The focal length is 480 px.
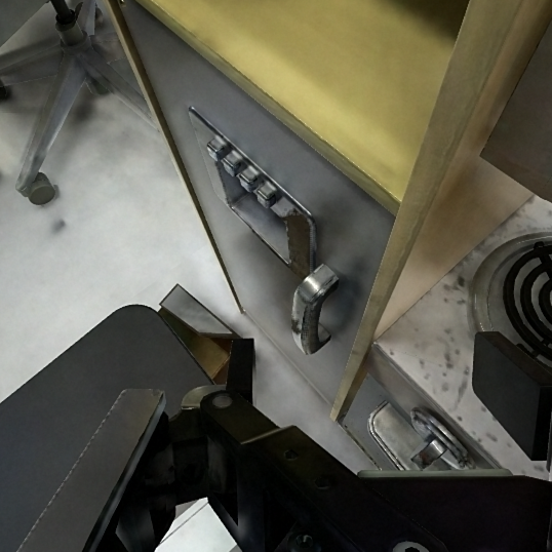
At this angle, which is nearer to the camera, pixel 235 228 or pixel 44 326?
pixel 235 228

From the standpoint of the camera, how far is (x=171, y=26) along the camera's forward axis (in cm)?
26.1

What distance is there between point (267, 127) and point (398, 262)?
104 mm

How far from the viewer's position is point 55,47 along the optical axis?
1057 mm

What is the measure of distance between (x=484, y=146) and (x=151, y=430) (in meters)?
0.14

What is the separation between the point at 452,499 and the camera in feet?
0.29

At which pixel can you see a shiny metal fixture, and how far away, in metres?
[434,440], 0.364 metres

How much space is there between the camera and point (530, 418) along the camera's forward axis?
0.426 ft

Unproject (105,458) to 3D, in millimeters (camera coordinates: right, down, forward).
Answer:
(-32, 34, 89)

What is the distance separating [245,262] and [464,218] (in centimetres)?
35.4

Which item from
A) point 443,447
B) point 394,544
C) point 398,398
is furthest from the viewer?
point 398,398

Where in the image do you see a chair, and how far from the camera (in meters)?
(89, 56), 1.033 meters

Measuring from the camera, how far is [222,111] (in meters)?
0.30

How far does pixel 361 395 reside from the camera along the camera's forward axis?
0.56 m

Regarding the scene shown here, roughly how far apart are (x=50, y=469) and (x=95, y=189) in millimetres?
1014

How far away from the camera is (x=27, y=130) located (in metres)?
1.20

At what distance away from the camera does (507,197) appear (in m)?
0.31

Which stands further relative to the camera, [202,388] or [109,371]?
[109,371]

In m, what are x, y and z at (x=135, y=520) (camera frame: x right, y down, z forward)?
(-0.027, 0.047, 0.094)
